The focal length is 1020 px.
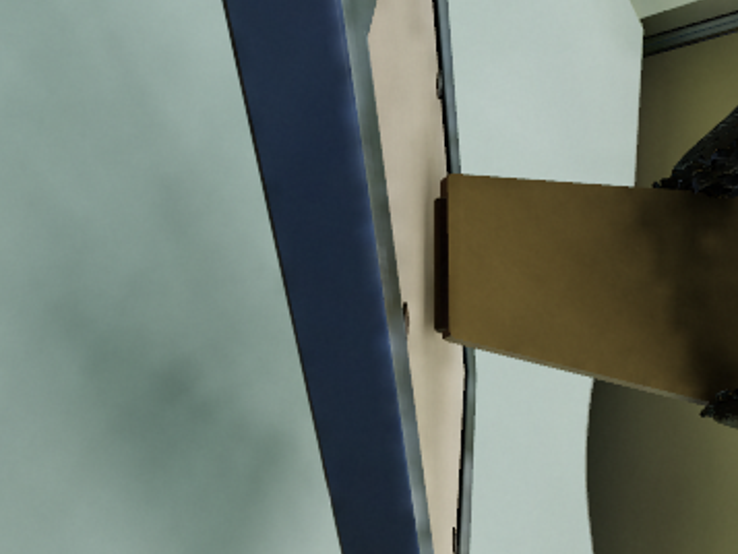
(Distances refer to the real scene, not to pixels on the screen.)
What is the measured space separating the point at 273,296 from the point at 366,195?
0.639 feet

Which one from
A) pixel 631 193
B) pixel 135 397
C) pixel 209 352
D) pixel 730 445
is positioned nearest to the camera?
pixel 631 193

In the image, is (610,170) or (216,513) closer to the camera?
(216,513)

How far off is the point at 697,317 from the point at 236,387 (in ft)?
0.417

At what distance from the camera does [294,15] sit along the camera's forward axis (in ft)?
0.355

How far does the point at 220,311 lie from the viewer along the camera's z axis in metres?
0.290

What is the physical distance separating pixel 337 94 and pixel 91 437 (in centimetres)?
15.4

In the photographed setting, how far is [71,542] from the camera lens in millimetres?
230

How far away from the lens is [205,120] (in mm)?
298

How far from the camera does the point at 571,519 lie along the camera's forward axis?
48.8 cm

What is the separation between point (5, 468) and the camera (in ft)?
0.713

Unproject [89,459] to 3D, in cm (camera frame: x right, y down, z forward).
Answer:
(-6.7, 4.4, 23.9)

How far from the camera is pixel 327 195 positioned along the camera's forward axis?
122 mm

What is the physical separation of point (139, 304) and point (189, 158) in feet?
0.163

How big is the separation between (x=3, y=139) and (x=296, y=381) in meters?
0.124

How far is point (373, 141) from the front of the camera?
0.431 feet

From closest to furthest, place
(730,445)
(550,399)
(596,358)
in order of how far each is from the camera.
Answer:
(596,358) < (550,399) < (730,445)

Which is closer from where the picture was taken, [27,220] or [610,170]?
[27,220]

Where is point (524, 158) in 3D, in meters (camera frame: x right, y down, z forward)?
(0.075, -0.058, 0.509)

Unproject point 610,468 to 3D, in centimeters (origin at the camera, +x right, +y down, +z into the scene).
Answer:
(13.6, 10.8, 58.9)

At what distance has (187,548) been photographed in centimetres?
26.3

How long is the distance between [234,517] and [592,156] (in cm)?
38.3
